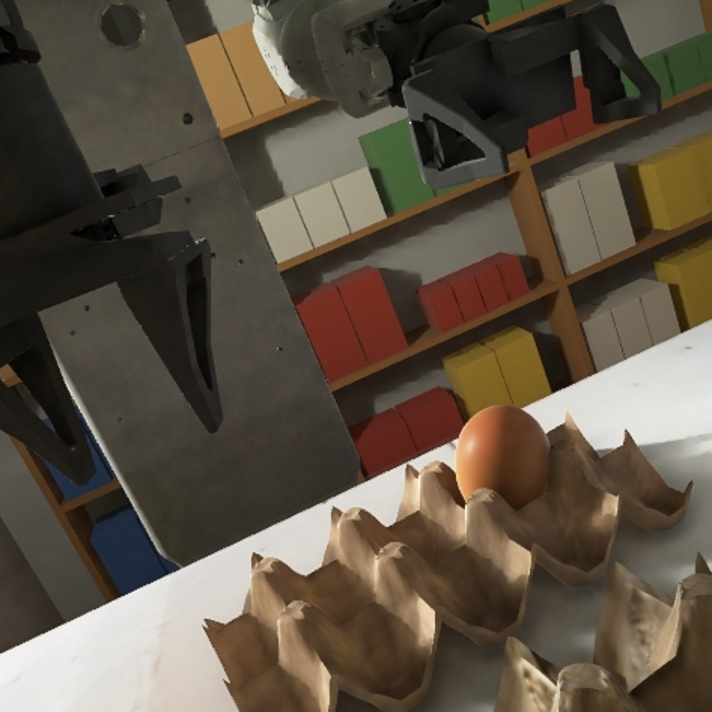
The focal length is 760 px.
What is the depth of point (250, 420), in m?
0.623
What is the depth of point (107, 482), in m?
2.150
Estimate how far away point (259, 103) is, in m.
2.023
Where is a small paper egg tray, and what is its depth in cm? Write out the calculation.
Position in the image: (360, 590)
Endpoints: (228, 691), (641, 450)
Apparent span = sqrt((641 - 228)^2 + (691 - 450)^2) = 478 px
Real span ≈ 21.9 cm
Depth = focal length * real span / apparent span = 760 * 21.9 / 478 = 34.8 cm
